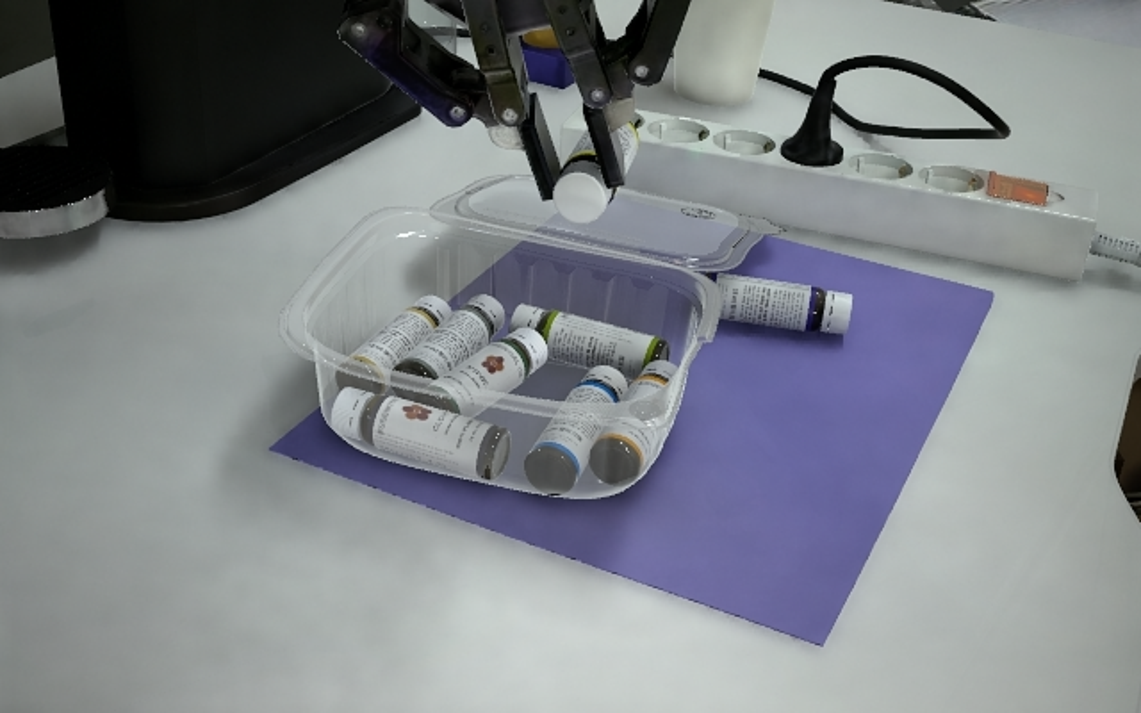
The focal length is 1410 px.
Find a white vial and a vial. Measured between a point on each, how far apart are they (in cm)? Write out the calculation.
White vial: pixel (783, 300), depth ≈ 73.2 cm
Vial: pixel (578, 196), depth ≈ 54.5 cm
Gap across the image ≈ 11.2 cm
Depth gap = 73.2 - 54.5 = 18.7 cm
Straight-line distance = sqrt(gap across the image^2 + depth gap^2) = sqrt(11.2^2 + 18.7^2) = 21.8 cm
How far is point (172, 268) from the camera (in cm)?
77.0
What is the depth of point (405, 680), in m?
0.516
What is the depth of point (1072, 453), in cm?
66.7
